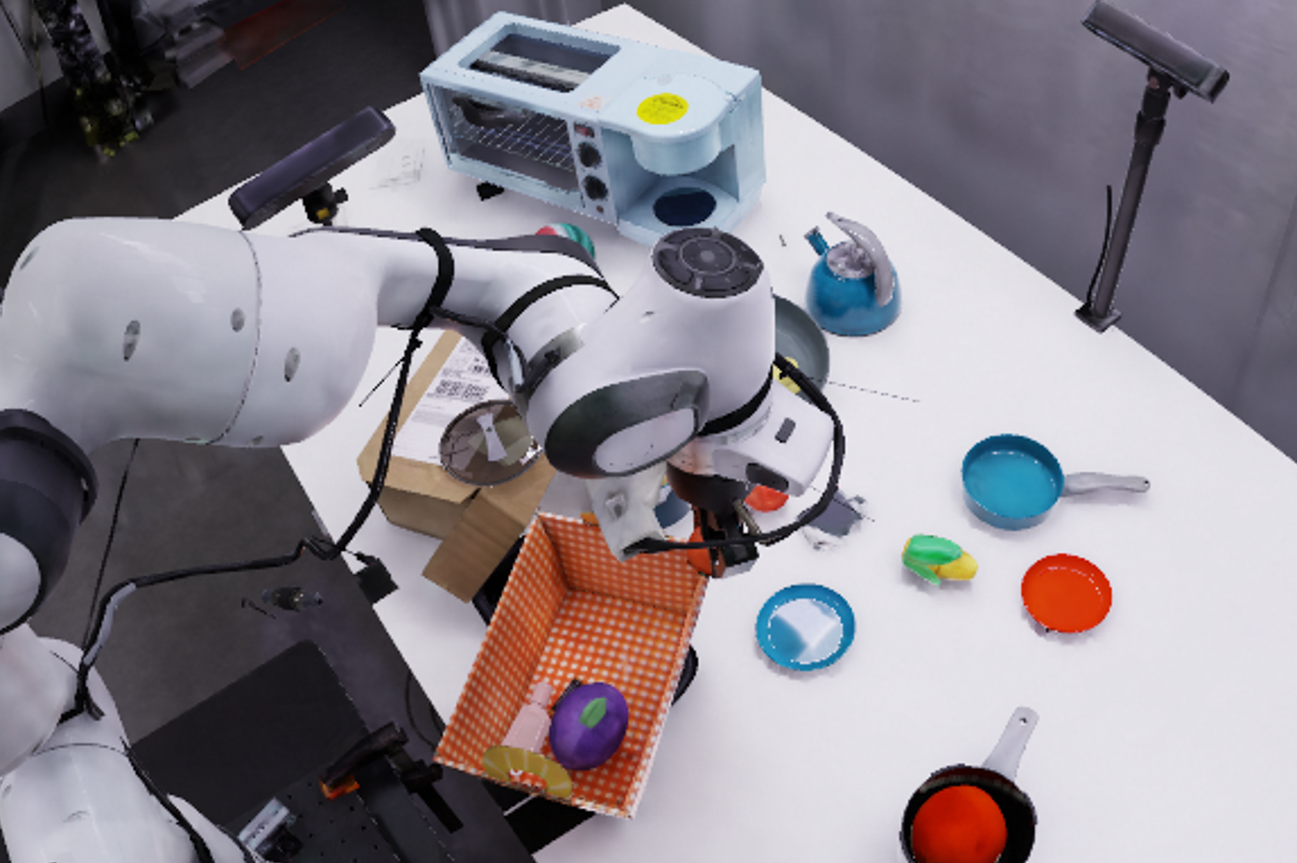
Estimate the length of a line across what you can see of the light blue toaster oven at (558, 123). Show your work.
Physical span ≈ 49.2 cm
Edges: (425, 94), (765, 170)
Apparent span = √((765 − 425)² + (170 − 94)²) = 348 px
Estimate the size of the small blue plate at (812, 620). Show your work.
Physical span ≈ 10.1 cm
Edges: (754, 626), (856, 626)
Apparent span = 856 − 754 = 102 px
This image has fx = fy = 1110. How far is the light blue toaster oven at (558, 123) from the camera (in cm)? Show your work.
Distance from the camera = focal length × physical span ÷ apparent span = 1110 × 49.2 ÷ 348 = 156.9 cm
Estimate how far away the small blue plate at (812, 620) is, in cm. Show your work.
Distance from the camera = focal length × physical span ÷ apparent span = 1110 × 10.1 ÷ 102 = 109.9 cm
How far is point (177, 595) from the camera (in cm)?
212.1
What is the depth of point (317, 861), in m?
0.993
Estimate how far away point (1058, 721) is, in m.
0.982
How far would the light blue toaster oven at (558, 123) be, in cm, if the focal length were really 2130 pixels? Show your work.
Distance from the camera = focal length × physical span ÷ apparent span = 2130 × 49.2 ÷ 348 = 301.1 cm
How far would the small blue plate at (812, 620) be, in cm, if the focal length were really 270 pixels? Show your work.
Distance from the camera = focal length × physical span ÷ apparent span = 270 × 10.1 ÷ 102 = 26.7 cm
